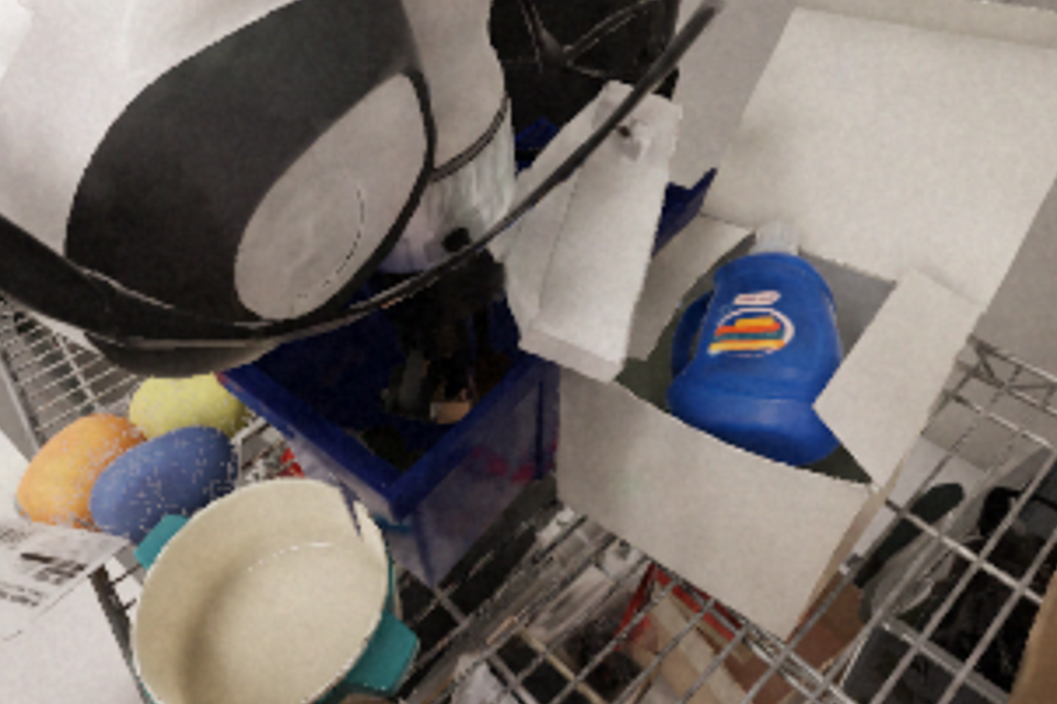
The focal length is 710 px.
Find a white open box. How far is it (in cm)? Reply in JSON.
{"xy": [869, 176], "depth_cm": 35.0}
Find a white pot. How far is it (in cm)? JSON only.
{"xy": [218, 614], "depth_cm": 39.5}
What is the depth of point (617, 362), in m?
0.251
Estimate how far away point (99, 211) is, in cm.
13.2
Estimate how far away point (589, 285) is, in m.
0.263
